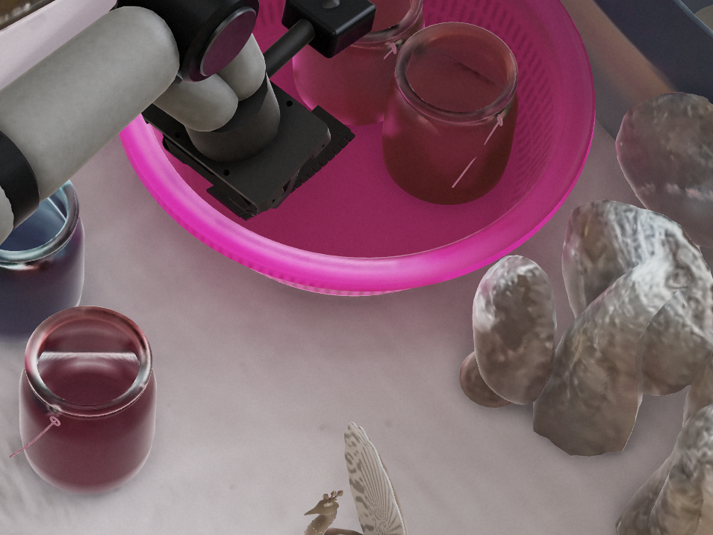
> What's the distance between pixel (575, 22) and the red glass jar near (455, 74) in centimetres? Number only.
9
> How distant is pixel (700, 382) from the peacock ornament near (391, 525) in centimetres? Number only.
21
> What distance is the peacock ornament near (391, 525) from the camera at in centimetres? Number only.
187
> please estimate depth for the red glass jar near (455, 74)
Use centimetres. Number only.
210
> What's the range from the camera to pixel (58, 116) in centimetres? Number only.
171
